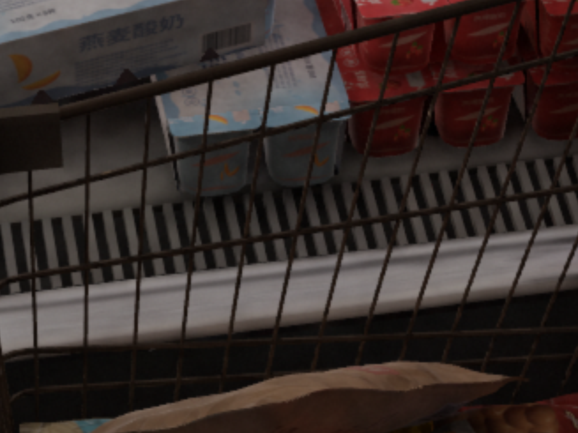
### Give the depth of the spot at pixel (327, 11) relative to the camera.
Around 184 centimetres

### Depth to the spot at pixel (30, 89), please.
Around 173 centimetres

### What's the 3D distance the spot at pixel (30, 89) to the spot at pixel (327, 11)?
Around 24 centimetres

